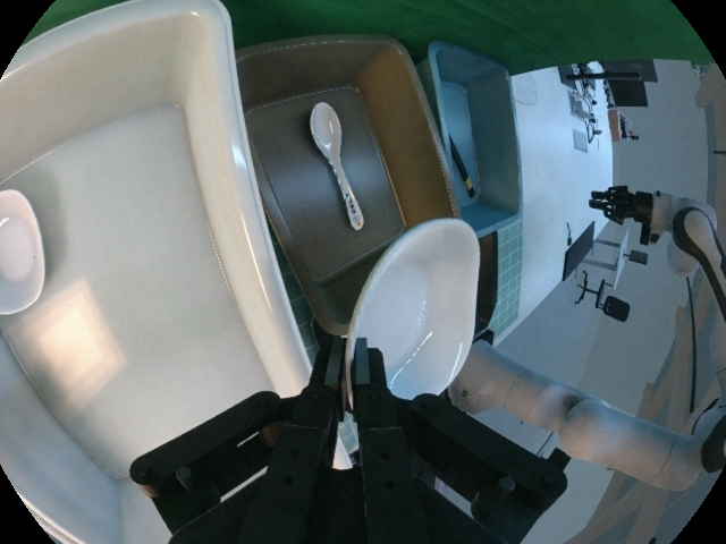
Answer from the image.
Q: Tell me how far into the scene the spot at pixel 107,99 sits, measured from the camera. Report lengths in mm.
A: Around 144 mm.
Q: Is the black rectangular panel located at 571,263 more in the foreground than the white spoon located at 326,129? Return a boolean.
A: False
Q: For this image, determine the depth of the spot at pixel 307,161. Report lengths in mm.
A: Around 320 mm.
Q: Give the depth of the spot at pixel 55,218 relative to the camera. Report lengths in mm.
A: Around 167 mm.
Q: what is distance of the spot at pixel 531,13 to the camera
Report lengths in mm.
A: Around 181 mm.
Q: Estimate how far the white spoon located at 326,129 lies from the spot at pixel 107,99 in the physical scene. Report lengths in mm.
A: Around 254 mm.
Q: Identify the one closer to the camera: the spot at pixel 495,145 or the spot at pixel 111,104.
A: The spot at pixel 111,104.
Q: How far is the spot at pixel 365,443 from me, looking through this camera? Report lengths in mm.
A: Around 66 mm.
